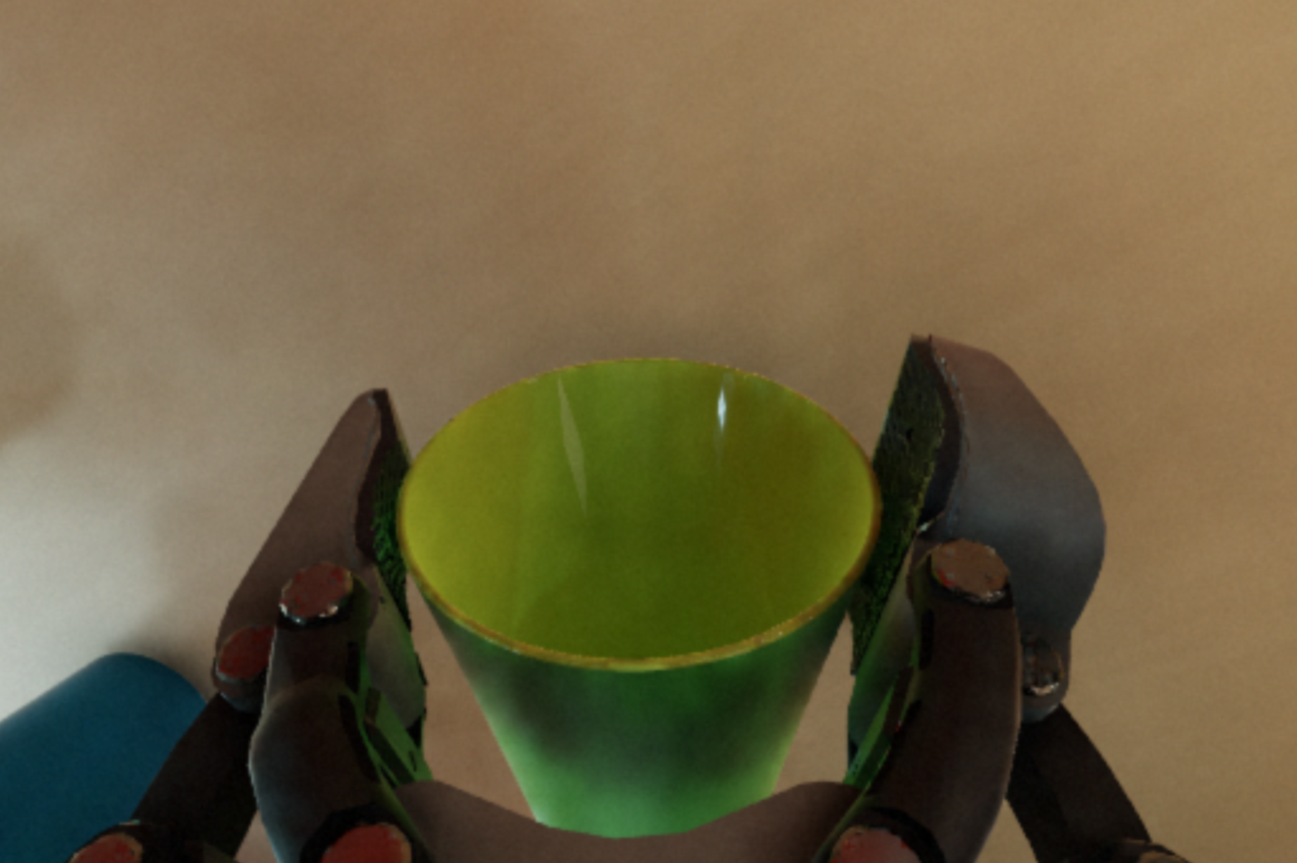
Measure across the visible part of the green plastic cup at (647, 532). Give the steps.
Real size ≈ 8.4 cm
Opposite edges: (562, 368), (776, 781)
Size in pixels = √((776 − 562)² + (781 − 368)²) = 465 px
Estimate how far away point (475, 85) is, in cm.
17.0
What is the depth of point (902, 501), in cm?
10.3
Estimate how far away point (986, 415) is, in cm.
8.6
